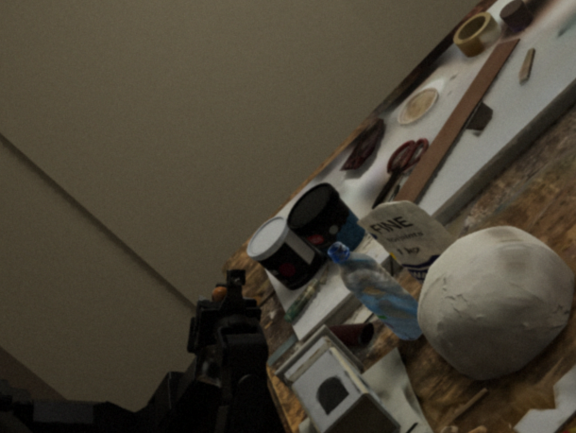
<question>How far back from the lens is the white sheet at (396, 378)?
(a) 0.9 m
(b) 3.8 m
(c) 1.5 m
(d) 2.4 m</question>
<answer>c</answer>
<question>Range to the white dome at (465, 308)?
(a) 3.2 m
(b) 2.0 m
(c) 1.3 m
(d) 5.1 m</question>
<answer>c</answer>
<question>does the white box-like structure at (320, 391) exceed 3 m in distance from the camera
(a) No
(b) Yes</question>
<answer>a</answer>
